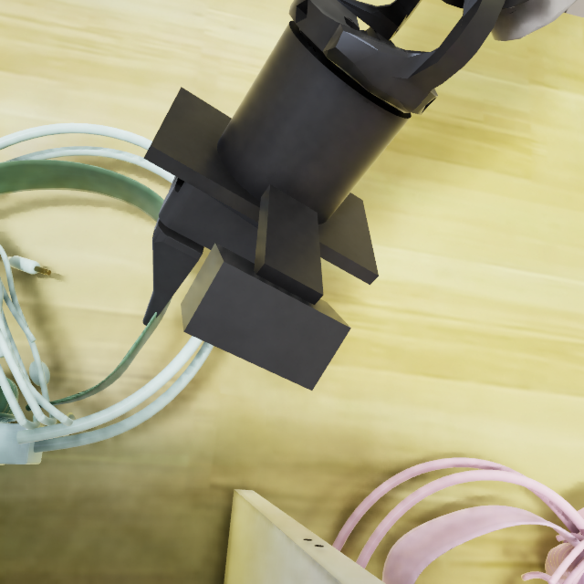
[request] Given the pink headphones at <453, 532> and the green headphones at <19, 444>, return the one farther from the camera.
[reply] the pink headphones
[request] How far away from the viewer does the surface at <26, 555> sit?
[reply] 29.6 cm
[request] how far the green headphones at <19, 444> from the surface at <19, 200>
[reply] 17.2 cm
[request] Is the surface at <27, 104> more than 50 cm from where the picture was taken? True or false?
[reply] false
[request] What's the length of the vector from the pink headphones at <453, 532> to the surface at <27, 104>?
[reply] 37.8 cm
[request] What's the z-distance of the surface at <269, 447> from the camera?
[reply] 33.8 cm
